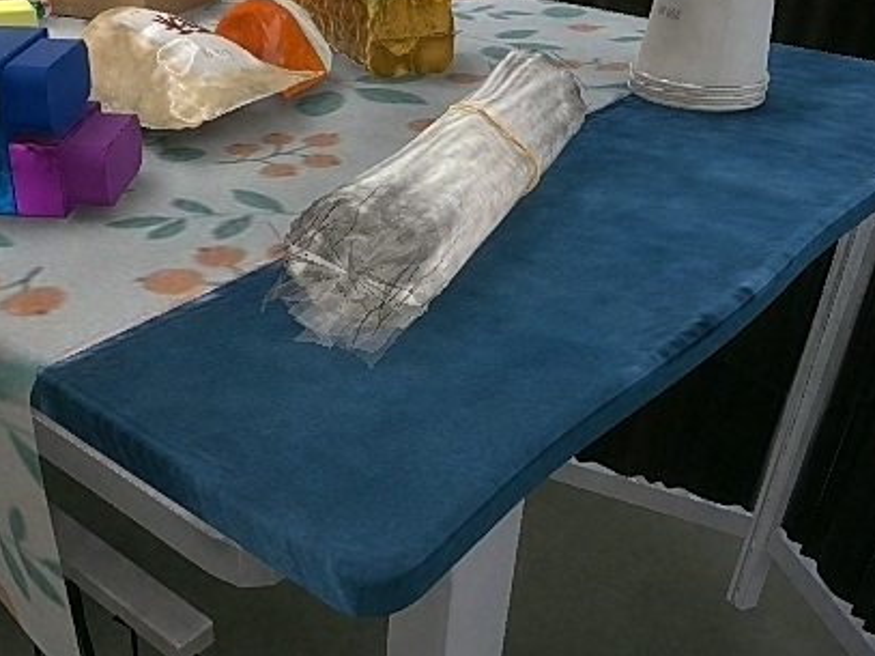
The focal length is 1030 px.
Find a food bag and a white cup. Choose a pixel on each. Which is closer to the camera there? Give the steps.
Food bag: at (218, 76), depth ~ 50.7 cm
White cup: at (678, 65), depth ~ 56.2 cm
Comparison: 50.7 < 56.2
Closer to the camera: food bag
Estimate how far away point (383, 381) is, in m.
0.325
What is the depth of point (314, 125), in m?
0.540
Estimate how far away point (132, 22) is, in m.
0.525
